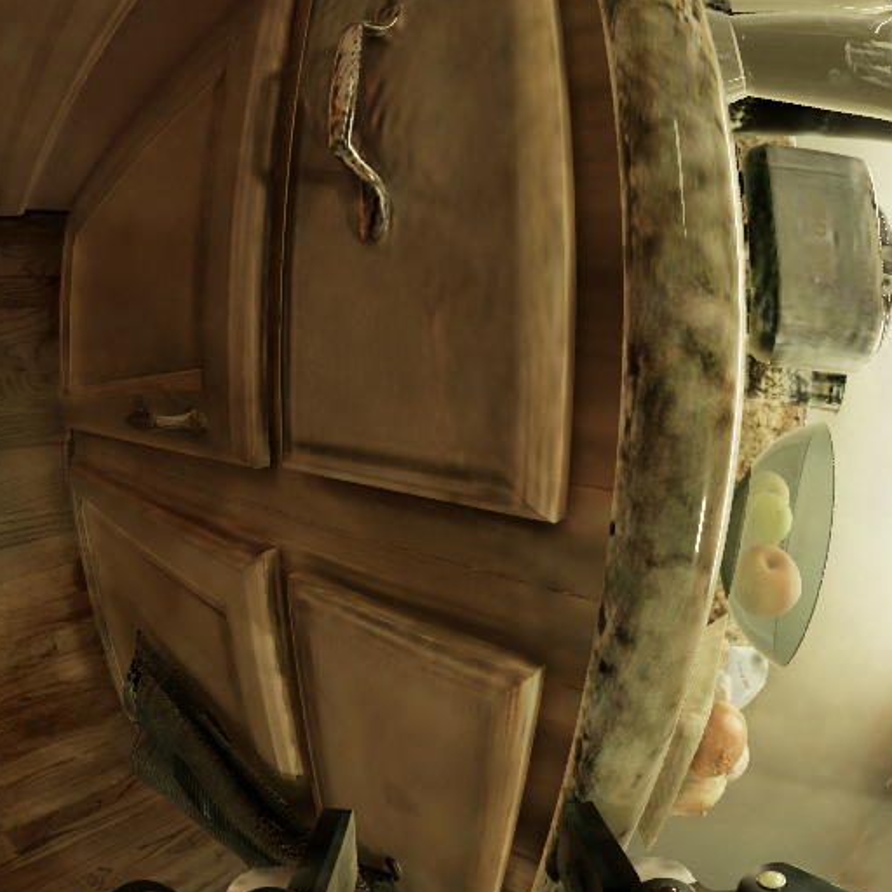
Question: I'm teleoperating. How do I nudge the gripper in its own frame to get to the cabinet door at (x=180, y=384), in cm?
Answer: 16.9 cm to the left, 17.5 cm up, 15.6 cm forward

Question: Please state the horizontal and vertical adjustment that aligns the gripper's axis with the glass bowl at (x=758, y=587). In cm, please.
Answer: 31.6 cm to the right, 2.9 cm up

Question: How far is it from the fingertips to the dark grey towel at (x=183, y=741), in cm?
Answer: Around 32.4 cm

Question: Can you confirm the jaws are lined up with the spot at (x=601, y=699) to within 3.8 cm?
Answer: No

Question: In this wrist-cam shot, should you move up or down to point straight at the spot at (x=122, y=399)?
Answer: Up

Question: fingertips to the glass bowl at (x=758, y=587), forward component along the gripper's axis only, in cm?
Answer: Around 30.0 cm

Question: I need to line up with the spot at (x=507, y=817). How far sideways, in cm?
Answer: 2.8 cm to the right

Question: what sideways move puts the gripper in line with the spot at (x=122, y=399), in cm?
Answer: 27.2 cm to the left

